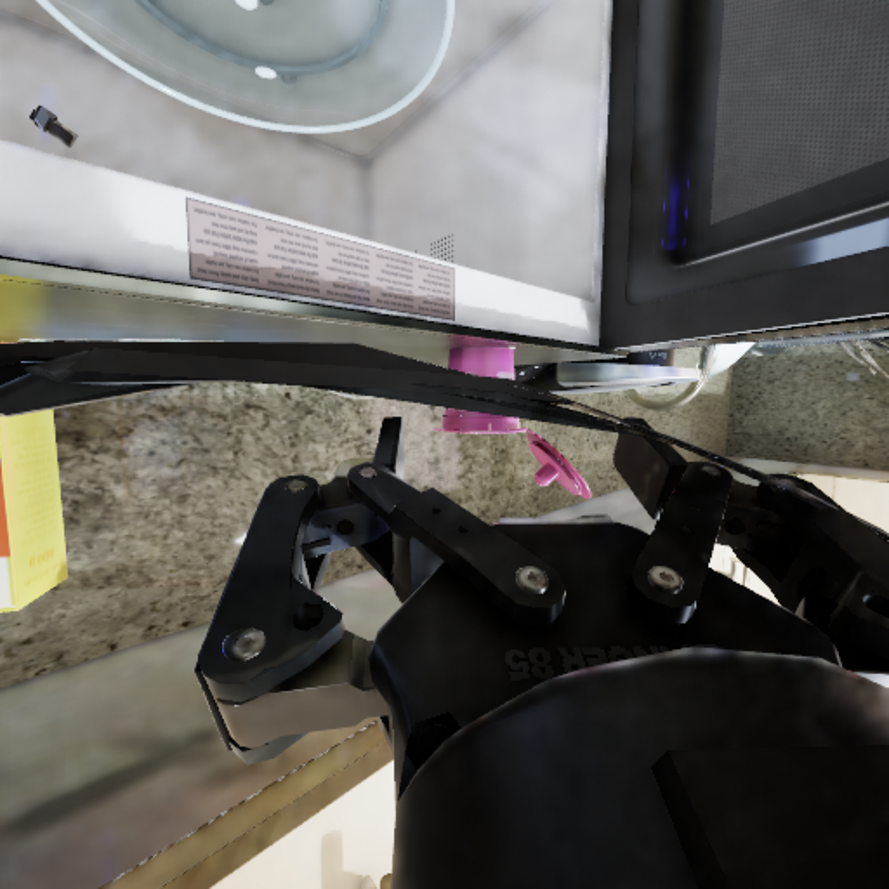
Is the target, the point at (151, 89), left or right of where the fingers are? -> left
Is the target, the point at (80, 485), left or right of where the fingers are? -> left
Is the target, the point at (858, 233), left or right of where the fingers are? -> right
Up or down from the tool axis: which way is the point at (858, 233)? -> up
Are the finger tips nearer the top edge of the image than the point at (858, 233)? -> no
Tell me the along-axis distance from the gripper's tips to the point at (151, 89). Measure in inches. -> 11.5
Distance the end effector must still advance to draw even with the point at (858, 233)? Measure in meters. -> 0.008
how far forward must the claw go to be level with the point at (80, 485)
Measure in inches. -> 7.3
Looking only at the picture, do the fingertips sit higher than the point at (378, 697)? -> yes
